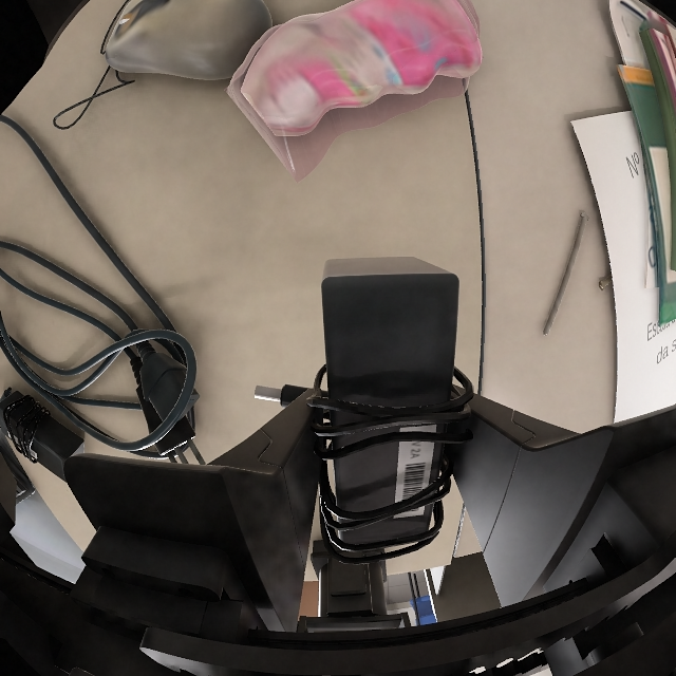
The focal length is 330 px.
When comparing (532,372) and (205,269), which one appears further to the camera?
(532,372)

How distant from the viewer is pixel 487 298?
0.190 meters

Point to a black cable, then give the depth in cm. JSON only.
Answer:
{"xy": [182, 429], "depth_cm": 18.3}

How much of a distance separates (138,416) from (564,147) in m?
0.354

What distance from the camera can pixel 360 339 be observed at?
7.1 cm

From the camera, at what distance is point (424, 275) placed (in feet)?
0.223

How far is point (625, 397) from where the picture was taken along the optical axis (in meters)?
0.213

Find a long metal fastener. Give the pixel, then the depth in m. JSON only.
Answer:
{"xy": [570, 265], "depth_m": 0.177}

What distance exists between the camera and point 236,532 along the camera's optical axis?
0.037 meters

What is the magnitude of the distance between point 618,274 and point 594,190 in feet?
0.202

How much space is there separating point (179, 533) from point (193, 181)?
0.597 feet

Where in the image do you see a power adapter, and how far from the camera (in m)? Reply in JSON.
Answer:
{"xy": [51, 435], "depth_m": 0.198}

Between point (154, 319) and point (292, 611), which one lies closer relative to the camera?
point (292, 611)

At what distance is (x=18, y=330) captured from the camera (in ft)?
0.623

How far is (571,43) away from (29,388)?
52.1cm

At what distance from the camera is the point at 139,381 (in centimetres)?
18.6

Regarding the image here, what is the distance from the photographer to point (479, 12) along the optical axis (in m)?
0.124

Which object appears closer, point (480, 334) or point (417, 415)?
point (417, 415)

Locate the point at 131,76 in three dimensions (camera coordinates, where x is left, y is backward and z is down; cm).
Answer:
(13.1, -13.5, -16.6)

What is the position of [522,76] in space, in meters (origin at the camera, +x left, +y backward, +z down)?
(-0.115, -0.140, -0.164)
